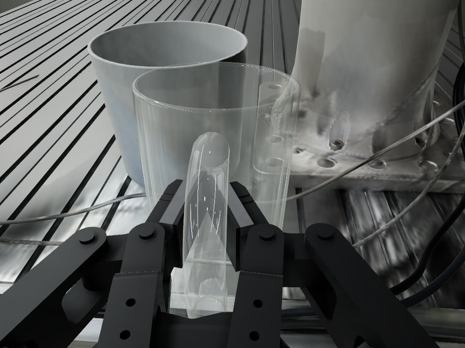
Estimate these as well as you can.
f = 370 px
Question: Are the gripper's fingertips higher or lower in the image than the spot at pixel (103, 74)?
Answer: The gripper's fingertips are lower in the image.

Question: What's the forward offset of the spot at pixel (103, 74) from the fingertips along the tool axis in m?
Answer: 0.148 meters forward.

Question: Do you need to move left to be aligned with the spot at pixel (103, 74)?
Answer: Yes.

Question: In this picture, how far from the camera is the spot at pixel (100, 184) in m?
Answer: I'd estimate 0.349 meters.

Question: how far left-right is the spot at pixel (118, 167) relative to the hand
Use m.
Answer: Maybe 0.102 meters left.

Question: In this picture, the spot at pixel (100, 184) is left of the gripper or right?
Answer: Left!

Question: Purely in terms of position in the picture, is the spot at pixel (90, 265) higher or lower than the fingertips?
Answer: The spot at pixel (90, 265) is lower in the picture.

